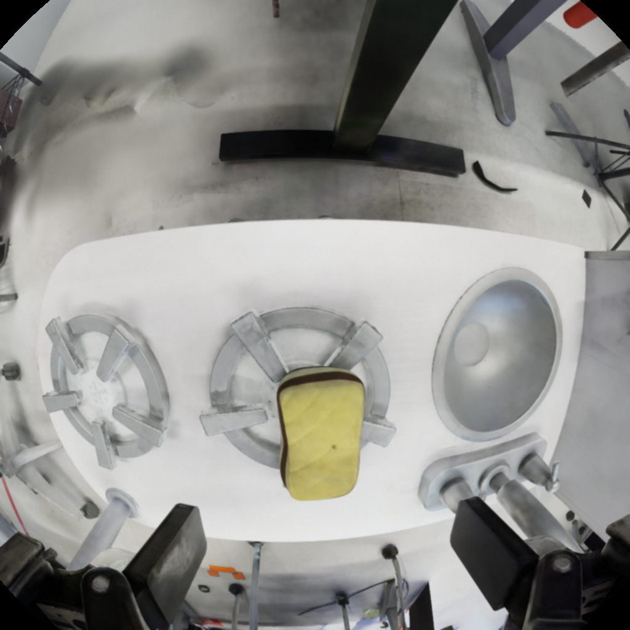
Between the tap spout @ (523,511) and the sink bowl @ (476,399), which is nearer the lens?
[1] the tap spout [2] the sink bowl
1
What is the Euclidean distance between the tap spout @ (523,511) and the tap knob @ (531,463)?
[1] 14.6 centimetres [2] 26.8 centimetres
1
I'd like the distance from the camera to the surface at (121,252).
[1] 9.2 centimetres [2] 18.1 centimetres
2
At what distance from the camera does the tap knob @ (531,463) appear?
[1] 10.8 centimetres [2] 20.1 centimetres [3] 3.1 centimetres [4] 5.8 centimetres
2
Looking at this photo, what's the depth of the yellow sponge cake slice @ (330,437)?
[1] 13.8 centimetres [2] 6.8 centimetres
1
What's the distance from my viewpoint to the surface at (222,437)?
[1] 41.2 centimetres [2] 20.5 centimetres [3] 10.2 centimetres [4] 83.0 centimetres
2
